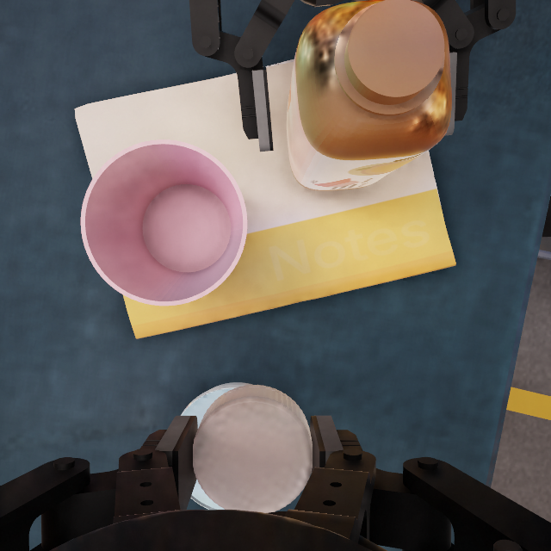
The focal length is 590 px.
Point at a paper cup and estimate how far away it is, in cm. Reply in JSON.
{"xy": [171, 240], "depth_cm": 35.6}
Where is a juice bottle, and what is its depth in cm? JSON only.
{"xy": [387, 52], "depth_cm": 19.4}
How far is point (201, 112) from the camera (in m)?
0.363
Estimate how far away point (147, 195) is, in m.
0.342
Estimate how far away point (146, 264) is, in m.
0.334
